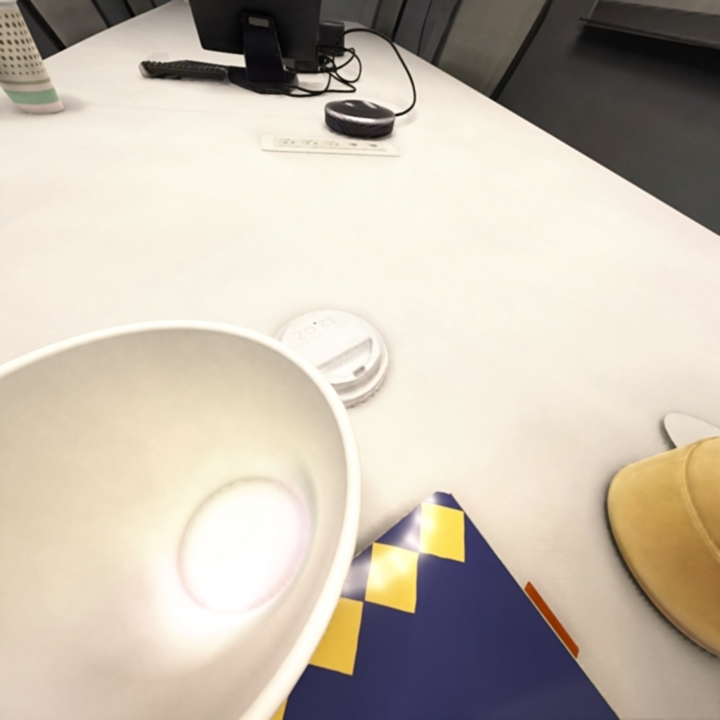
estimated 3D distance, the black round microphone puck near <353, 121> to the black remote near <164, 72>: 487 mm
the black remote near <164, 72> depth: 619 mm
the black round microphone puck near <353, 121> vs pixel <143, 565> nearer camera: Pixel <143, 565>
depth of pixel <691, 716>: 122 mm
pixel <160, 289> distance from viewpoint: 242 mm
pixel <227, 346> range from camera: 80 mm
